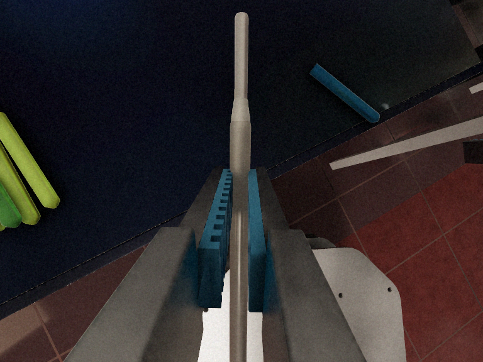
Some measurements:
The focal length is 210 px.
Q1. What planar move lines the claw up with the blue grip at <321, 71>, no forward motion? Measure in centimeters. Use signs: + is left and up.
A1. (-8.3, 5.8)

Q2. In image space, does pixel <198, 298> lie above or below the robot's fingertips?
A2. below

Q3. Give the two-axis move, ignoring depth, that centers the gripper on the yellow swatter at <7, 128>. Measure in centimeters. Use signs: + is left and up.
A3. (20.2, 0.8)

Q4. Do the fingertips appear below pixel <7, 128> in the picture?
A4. yes

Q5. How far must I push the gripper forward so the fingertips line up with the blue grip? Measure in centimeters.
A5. 17.9

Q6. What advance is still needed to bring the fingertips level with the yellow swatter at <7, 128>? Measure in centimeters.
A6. 10.0

